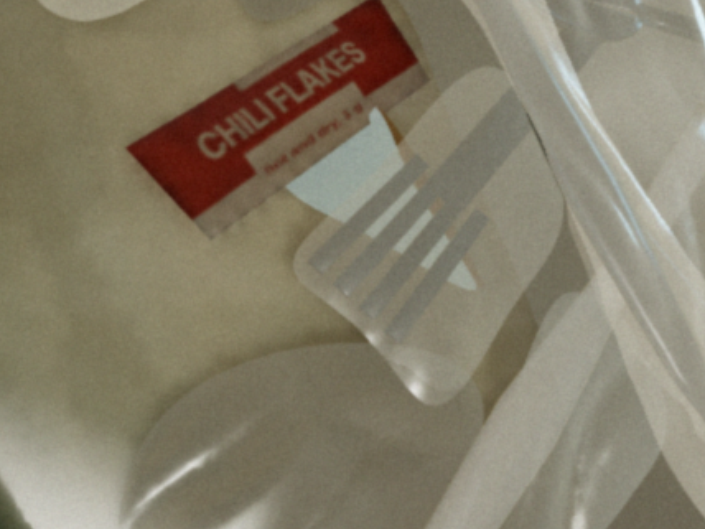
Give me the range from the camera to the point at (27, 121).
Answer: 10.0 centimetres.
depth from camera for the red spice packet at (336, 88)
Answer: 11.7 centimetres.
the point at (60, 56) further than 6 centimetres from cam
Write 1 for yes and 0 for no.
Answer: 1
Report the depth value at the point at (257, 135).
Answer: 10.9 centimetres.
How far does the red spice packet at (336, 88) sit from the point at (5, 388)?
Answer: 8.4 centimetres.
